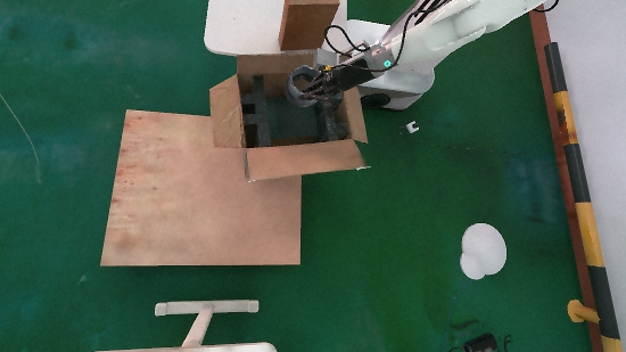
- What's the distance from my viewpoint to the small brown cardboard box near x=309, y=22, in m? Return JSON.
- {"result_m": 0.93}
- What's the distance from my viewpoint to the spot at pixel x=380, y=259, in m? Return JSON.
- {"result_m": 1.75}
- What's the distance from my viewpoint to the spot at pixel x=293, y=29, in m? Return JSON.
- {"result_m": 0.95}
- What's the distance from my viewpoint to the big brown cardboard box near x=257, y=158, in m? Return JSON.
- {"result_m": 0.87}
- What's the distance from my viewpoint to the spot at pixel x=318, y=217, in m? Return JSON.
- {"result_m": 1.69}
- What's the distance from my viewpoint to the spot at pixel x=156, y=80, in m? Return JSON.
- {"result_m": 1.58}
